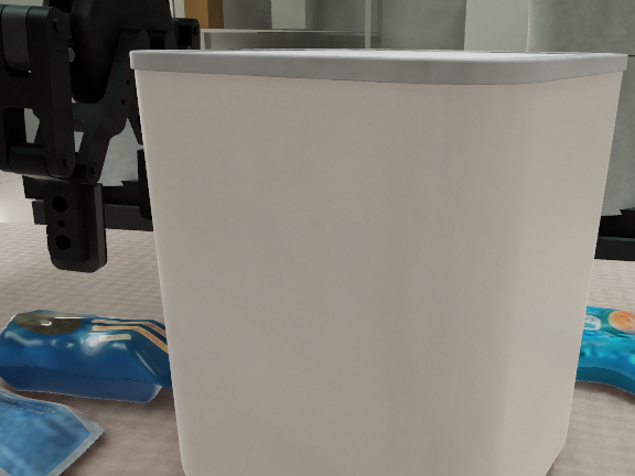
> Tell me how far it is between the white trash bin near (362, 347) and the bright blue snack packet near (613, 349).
0.198 m.
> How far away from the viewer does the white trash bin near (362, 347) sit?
0.180 m.
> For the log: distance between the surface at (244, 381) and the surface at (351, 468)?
0.045 m.
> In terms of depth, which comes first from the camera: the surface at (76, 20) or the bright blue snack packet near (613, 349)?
The surface at (76, 20).
